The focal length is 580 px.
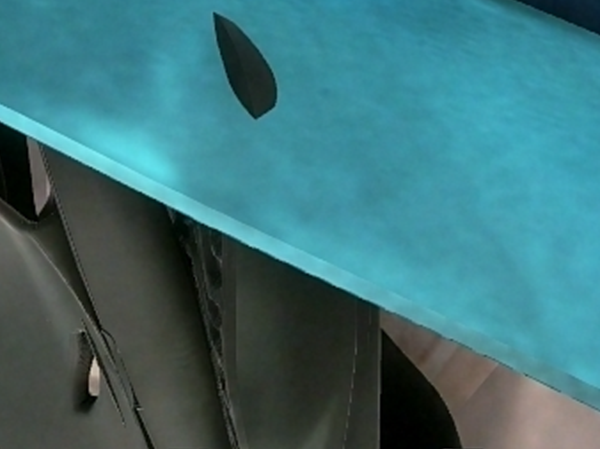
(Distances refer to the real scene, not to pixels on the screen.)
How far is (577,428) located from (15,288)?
0.471 feet

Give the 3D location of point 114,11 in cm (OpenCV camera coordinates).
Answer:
(-3.4, -3.9, 10.1)

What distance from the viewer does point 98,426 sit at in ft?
0.528

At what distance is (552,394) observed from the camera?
16.6 cm

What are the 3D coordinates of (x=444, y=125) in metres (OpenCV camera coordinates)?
(0.025, -0.018, 0.101)

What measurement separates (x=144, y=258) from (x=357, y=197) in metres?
0.055

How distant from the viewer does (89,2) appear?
0.333ft

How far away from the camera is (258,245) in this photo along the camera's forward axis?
0.080 m

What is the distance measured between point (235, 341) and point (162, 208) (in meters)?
0.037

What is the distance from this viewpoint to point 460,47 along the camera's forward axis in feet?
0.392

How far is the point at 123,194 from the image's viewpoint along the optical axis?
0.114 metres

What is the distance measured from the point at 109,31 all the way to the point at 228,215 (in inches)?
1.75

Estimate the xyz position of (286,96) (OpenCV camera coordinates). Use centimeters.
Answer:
(-0.2, -2.2, 9.7)

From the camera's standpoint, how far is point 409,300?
0.076 meters

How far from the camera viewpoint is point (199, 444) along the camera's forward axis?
0.559 ft

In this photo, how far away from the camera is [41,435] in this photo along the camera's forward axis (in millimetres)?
172

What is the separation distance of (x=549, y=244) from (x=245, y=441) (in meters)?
0.067
